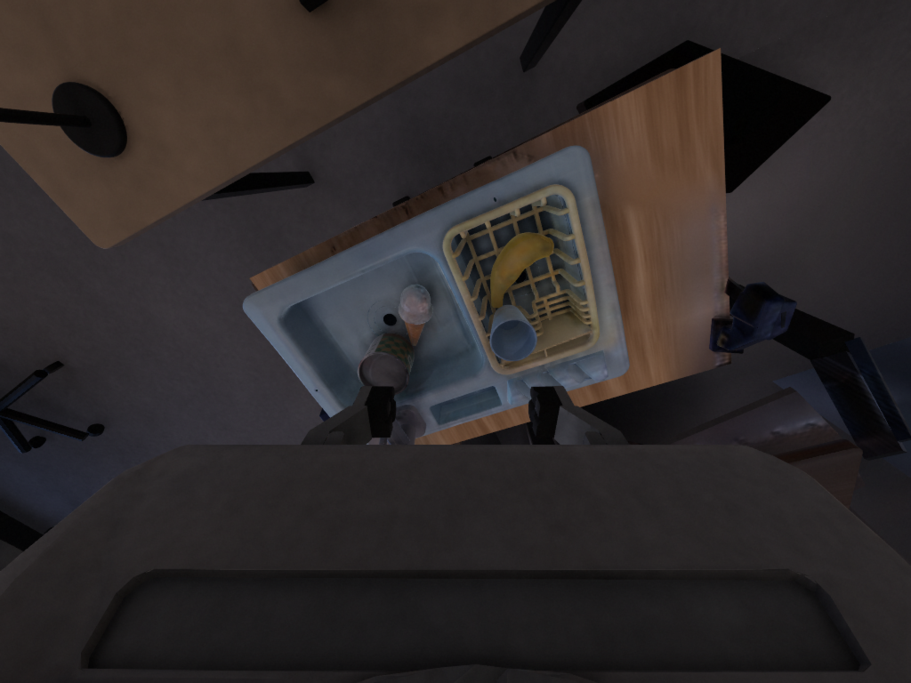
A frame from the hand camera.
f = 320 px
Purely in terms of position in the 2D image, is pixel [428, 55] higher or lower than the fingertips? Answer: higher
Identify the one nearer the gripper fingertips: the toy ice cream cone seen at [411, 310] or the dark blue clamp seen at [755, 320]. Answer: toy ice cream cone
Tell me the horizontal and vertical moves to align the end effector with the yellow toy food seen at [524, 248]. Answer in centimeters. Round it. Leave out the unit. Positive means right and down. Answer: 7, -3
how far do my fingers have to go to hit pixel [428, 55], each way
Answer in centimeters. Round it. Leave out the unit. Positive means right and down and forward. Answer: -3, -22, 31
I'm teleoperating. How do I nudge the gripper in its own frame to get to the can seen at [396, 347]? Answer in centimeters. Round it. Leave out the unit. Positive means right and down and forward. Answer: -8, 9, 23
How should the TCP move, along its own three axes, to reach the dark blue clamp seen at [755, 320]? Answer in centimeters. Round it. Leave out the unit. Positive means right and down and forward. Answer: 35, 5, 21
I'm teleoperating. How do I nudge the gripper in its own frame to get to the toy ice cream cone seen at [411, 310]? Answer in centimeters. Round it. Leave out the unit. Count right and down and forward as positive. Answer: -5, 4, 22
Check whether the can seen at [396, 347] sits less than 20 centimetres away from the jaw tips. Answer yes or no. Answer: no
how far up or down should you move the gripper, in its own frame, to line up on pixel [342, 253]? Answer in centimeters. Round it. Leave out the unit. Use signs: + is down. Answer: -3
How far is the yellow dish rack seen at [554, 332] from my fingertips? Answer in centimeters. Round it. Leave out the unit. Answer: 25
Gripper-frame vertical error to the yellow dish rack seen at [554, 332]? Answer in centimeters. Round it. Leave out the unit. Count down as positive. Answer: 6
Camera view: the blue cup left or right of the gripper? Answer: right
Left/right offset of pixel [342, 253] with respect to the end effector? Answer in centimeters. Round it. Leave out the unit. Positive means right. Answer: -12
